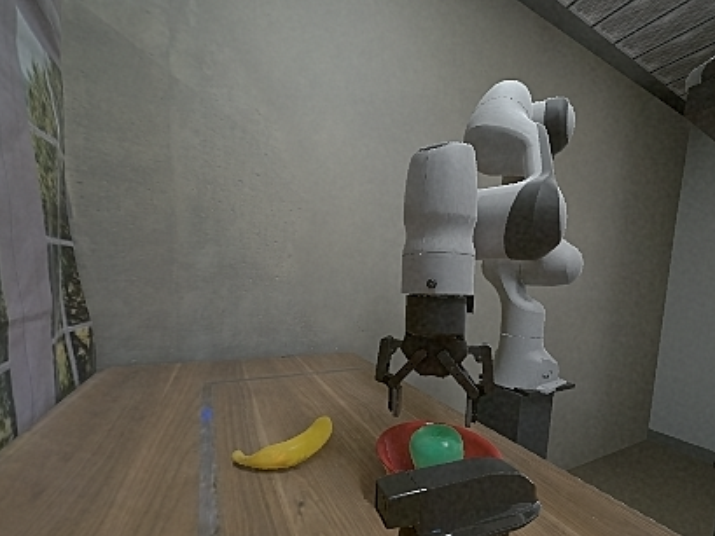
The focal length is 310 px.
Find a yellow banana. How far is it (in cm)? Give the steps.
Position in the image: (317, 437)
Edge pixels: (244, 465), (331, 431)
Span in the image = √((331 − 244)² + (465 − 431)²) = 93 px
Actual span ≈ 13.5 cm
Depth = focal length × actual span ÷ span in the image = 310 × 13.5 ÷ 93 = 45.0 cm
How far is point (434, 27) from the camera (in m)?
1.20
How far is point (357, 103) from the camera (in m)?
1.09
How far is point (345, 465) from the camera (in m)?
0.45
